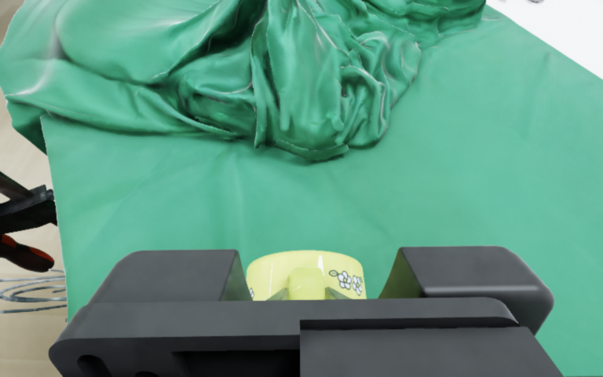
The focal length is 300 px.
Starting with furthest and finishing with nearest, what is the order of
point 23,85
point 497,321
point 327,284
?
point 23,85
point 327,284
point 497,321

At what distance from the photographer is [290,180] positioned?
0.316m

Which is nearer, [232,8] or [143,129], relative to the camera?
[232,8]

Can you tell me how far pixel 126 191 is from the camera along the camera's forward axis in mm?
308

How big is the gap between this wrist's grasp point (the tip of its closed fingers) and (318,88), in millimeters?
227

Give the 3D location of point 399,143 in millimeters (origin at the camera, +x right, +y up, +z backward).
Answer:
(116, 54, -352)

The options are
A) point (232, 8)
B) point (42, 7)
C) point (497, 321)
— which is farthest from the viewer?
point (42, 7)

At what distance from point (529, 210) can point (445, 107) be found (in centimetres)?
15.6

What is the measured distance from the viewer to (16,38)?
0.436 m

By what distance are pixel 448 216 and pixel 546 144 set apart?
17.1 cm

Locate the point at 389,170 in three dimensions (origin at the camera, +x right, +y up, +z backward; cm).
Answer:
(9.8, 2.1, -33.2)

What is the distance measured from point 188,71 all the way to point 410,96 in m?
0.276

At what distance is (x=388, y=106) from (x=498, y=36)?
270 millimetres

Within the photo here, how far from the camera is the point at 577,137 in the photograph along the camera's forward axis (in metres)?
0.362

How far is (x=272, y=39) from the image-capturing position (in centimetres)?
27.3

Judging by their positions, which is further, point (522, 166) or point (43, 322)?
point (43, 322)

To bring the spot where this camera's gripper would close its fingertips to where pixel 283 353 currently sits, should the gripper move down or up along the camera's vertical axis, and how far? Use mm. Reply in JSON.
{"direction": "up", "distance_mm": 33}

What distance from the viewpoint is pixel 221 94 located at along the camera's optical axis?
0.981 feet

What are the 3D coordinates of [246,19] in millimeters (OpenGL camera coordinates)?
(-57, 175, -307)

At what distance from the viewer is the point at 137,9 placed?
388 millimetres

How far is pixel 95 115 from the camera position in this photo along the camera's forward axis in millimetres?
341

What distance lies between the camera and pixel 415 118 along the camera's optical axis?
0.373 metres

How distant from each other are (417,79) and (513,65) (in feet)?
0.501

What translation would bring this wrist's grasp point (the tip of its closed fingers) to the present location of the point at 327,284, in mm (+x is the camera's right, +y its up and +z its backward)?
(13, -1, -17)

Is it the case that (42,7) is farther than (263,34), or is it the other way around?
(42,7)

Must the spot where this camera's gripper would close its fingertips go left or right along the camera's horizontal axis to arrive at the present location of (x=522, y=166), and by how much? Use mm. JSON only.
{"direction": "right", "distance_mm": 250}

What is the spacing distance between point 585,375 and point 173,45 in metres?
0.482
